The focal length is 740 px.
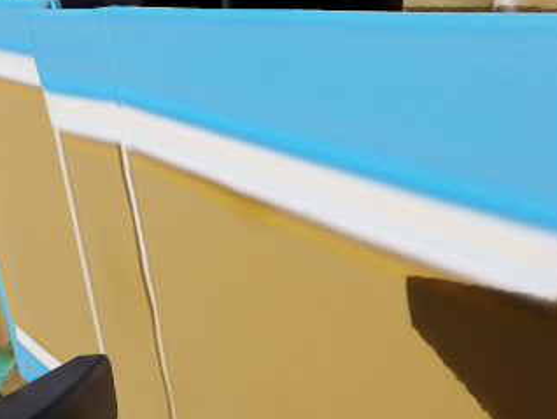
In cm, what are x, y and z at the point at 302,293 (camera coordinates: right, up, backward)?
(0.6, -1.9, -16.9)

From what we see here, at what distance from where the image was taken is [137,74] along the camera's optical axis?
0.664ft

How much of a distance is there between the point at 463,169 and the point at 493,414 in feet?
0.149

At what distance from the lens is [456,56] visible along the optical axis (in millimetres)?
110

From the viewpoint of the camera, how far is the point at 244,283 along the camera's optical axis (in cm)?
19.0

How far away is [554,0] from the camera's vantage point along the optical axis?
6.67 inches

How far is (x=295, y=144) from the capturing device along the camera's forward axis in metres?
0.152

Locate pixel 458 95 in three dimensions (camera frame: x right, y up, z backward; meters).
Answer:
(0.028, 0.018, -0.112)

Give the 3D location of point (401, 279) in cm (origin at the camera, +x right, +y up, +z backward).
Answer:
(2.3, -1.3, -13.8)

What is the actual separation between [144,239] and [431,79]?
139mm

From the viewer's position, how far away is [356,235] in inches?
5.72

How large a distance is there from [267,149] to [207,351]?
81 mm

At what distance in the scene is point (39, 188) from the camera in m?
0.376

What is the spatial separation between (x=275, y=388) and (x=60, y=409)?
0.107 metres

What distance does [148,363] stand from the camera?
265 millimetres

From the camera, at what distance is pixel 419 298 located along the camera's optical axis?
136 mm

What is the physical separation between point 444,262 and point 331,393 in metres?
0.059

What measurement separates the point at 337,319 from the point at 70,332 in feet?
0.872
